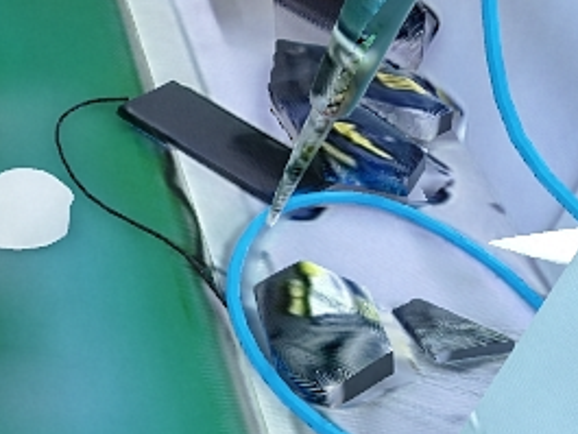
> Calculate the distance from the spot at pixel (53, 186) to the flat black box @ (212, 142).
6.5 in
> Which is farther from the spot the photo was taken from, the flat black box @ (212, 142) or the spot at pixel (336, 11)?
the spot at pixel (336, 11)
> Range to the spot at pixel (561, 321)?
20.6 in
